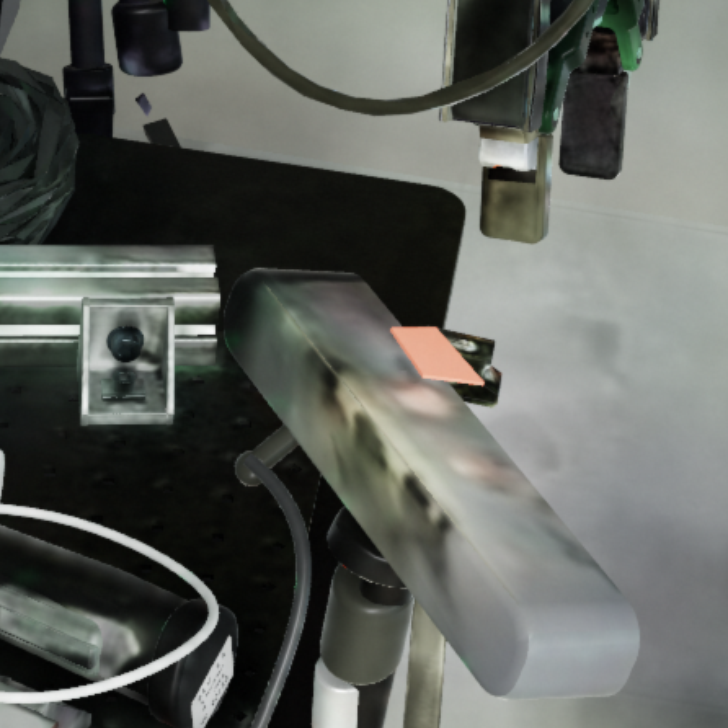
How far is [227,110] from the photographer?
2.980 metres

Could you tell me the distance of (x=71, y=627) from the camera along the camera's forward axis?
1263 millimetres

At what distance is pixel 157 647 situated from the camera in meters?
1.251

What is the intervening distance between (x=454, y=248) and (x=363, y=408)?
69.7 cm

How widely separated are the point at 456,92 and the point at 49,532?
0.448 meters

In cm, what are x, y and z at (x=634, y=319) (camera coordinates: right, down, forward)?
(23.1, -3.8, 279.8)

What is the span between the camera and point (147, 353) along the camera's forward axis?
4.730 feet

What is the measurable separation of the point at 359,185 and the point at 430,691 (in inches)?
9.79

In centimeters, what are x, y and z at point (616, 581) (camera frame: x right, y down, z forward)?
(19.5, 16.9, 253.4)

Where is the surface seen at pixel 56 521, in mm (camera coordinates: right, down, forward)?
(-122, 62, 1310)

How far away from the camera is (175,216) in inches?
61.71

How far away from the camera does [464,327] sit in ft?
9.071

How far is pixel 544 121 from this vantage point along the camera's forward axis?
104.3 centimetres

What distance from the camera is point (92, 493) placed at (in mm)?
1387

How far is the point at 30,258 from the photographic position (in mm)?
1446
